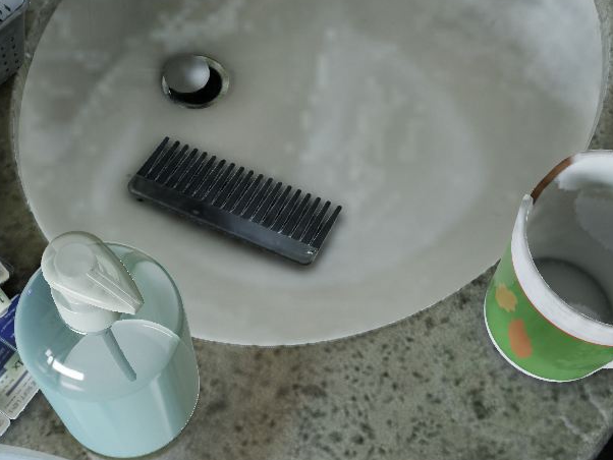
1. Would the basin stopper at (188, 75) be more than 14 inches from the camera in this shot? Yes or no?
yes
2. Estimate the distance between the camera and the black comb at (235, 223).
26.5 inches
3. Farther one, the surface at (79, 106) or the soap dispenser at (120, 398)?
the surface at (79, 106)
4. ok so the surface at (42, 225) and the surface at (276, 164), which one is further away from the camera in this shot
the surface at (276, 164)
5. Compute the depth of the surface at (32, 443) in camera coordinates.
18.8 inches
